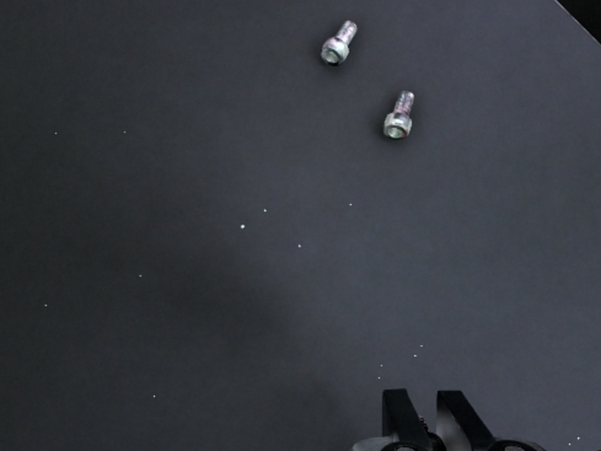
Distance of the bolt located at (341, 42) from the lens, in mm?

It's 265 millimetres away.

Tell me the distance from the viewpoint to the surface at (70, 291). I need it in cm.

It's about 23.9 centimetres away.

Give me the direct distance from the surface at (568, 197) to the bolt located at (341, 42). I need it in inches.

About 5.3 inches apart.

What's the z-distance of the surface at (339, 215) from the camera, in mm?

250 millimetres from the camera.

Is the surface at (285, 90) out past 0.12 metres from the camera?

yes

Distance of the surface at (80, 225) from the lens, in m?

Around 0.249 metres.

